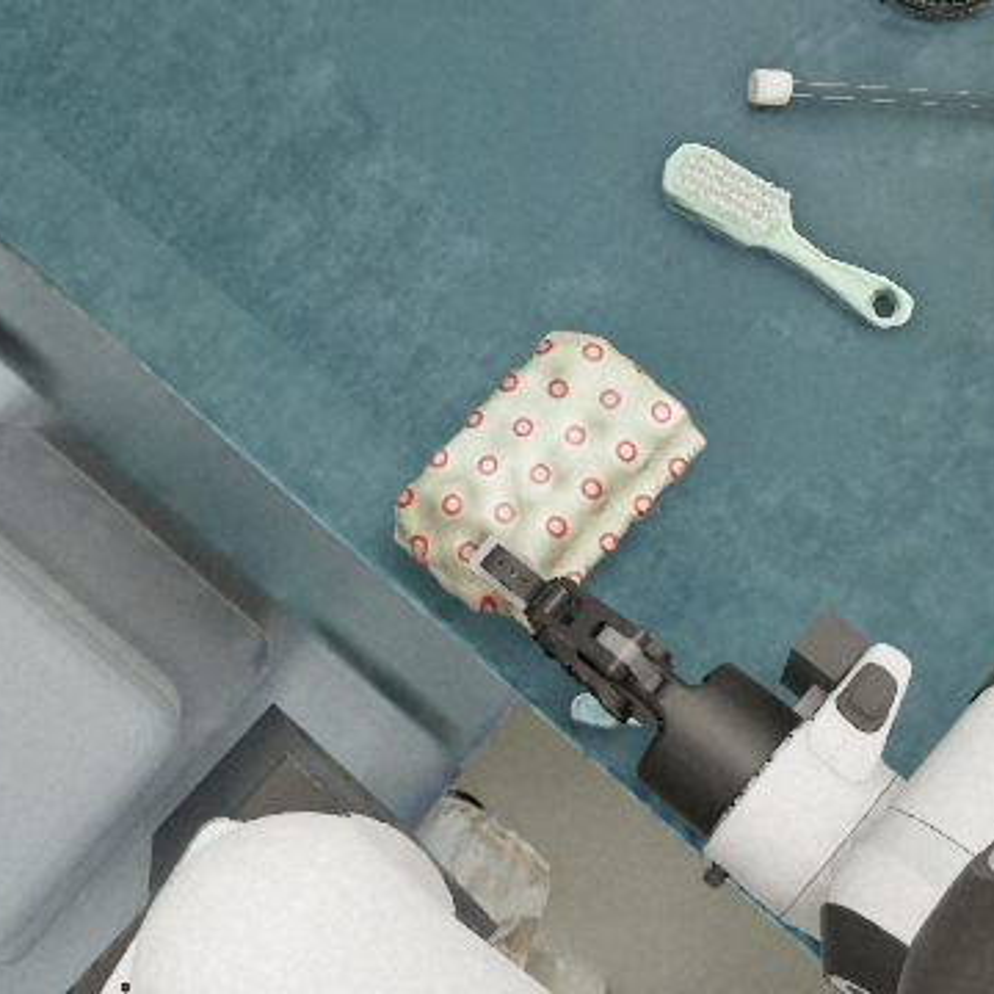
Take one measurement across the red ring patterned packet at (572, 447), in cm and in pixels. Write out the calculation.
True span ≈ 15.3 cm
Endpoints: (444, 590), (642, 370)
Apparent span = √((642 - 444)² + (590 - 370)²) = 296 px
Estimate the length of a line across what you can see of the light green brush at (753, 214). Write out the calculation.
True span ≈ 16.6 cm
Endpoints: (665, 162), (911, 309)
Apparent span = √((911 - 665)² + (309 - 162)²) = 287 px
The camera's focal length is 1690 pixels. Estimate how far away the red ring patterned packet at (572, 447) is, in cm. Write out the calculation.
Depth = focal length × true span / apparent span = 1690 × 15.3 / 296 = 87.4 cm
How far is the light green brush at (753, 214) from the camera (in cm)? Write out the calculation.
Depth = focal length × true span / apparent span = 1690 × 16.6 / 287 = 97.7 cm
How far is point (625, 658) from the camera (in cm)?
77.6
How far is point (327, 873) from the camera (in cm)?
55.1
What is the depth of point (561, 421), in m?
0.863
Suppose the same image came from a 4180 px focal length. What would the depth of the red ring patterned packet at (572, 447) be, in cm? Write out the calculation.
Depth = focal length × true span / apparent span = 4180 × 15.3 / 296 = 216.1 cm
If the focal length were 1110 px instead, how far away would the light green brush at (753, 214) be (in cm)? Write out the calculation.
Depth = focal length × true span / apparent span = 1110 × 16.6 / 287 = 64.2 cm
